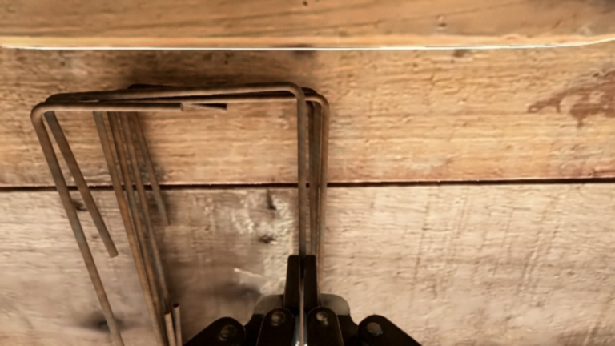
depth margin the surface at (44, 255) over the rusty stirrup at (65, 103) (cm) = 6.4
camera range to the surface at (437, 263) (cm) = 19.0
nearest pick (the surface at (577, 214), the surface at (322, 35)) = surface at (322, 35)
the surface at (430, 124) observed depth (cm) = 15.7
real distance the surface at (44, 255) to the rusty stirrup at (65, 103) (cm) = 12.2
distance from camera to the surface at (600, 147) (cm) = 16.3
